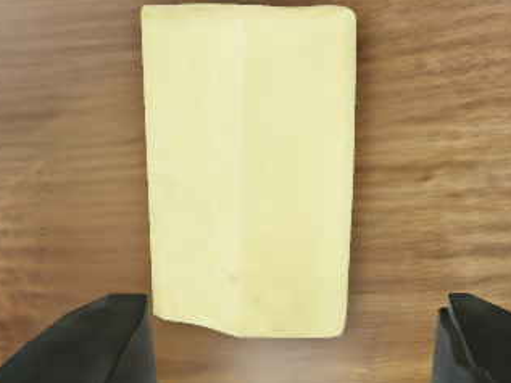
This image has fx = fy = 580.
Question: is the yellow cloth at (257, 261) on the gripper's right side
Answer: No.

Question: Give the along-axis distance from the fingertip plane to the yellow cloth.
Answer: Roughly 86 mm.

Question: In the eye-in-hand camera, how far vertically is point (89, 115) from the gripper's approach line?
Answer: Up by 24 mm.

Question: Left or right: where is point (89, 115) relative to the jaws?
Answer: Left.

Question: Is the gripper going to be short of point (89, 115) even after moving 200 mm in the direction it points?
Answer: No.

